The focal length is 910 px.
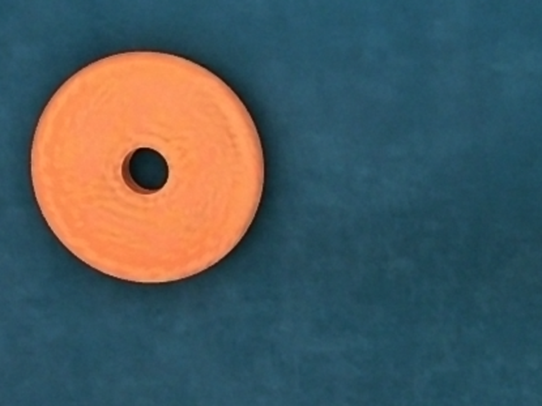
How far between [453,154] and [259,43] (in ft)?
0.278

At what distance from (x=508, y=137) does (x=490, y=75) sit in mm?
25

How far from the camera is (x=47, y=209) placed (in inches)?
13.66

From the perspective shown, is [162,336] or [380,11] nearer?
[380,11]

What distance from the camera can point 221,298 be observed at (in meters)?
0.360

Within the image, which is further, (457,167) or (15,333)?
(15,333)

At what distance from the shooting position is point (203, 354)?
0.364m

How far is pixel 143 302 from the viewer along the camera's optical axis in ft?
1.191

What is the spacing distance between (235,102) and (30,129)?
0.081 m

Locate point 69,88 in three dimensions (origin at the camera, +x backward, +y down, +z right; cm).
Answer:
(-34.0, -4.2, -7.3)

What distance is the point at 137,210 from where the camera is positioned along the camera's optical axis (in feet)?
1.129

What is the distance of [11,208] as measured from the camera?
14.22 inches

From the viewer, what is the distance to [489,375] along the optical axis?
35.7cm

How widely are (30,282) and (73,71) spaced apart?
85mm

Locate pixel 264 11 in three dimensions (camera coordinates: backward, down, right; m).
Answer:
(-0.343, -0.071, -0.002)

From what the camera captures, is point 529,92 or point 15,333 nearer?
point 529,92

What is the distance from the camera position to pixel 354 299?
1.170 feet
